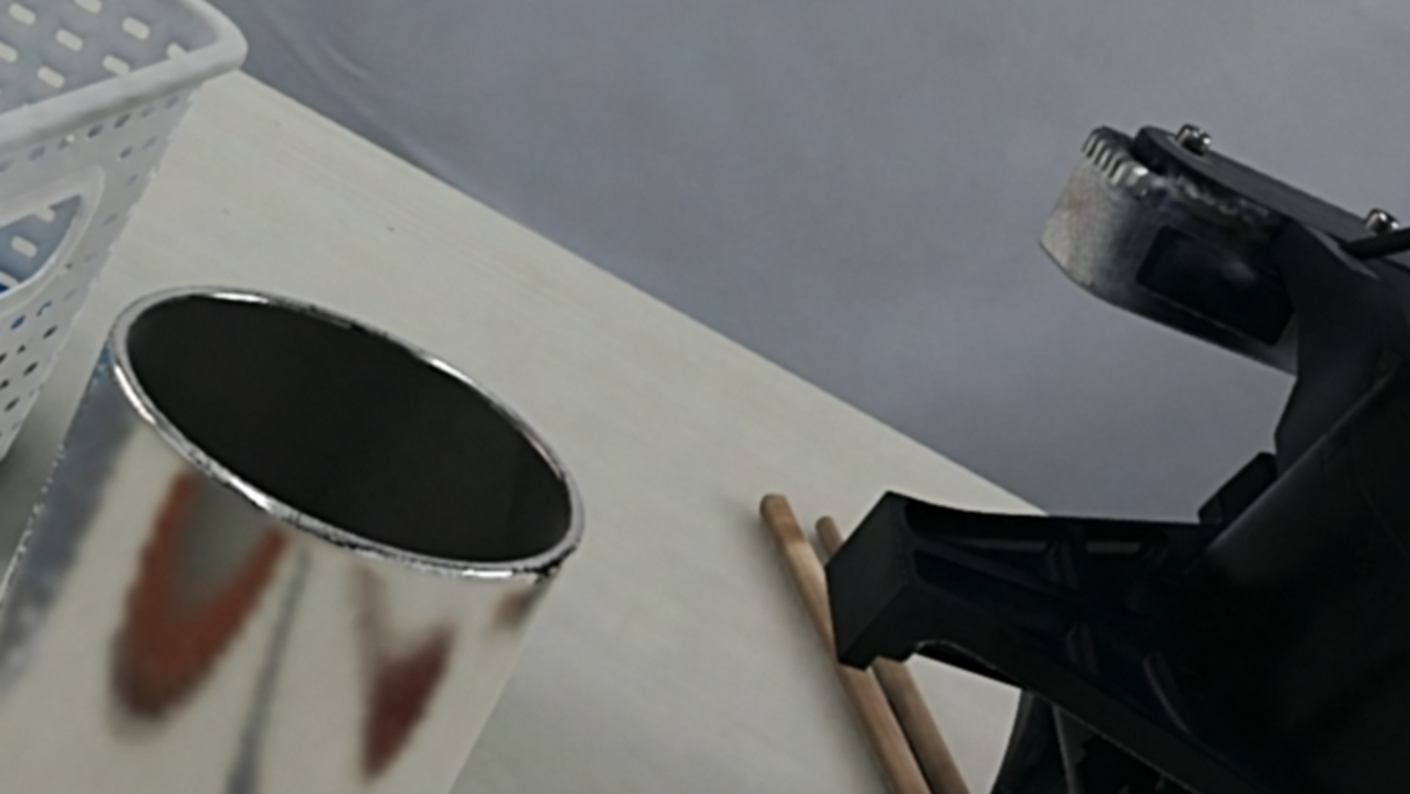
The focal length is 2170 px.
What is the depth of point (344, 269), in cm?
56.0
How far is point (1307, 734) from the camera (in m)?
0.32
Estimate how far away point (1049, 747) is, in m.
0.38
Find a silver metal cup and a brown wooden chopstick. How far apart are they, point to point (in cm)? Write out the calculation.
Silver metal cup: pixel (317, 589), depth ≈ 25.5 cm
Brown wooden chopstick: pixel (771, 507), depth ≈ 53.4 cm
Difference across the image ≈ 7.3 cm
Depth difference = 53.4 − 25.5 = 27.9 cm
Total distance = √(difference across the image² + depth difference²) = √(7.3² + 27.9²) = 28.8 cm
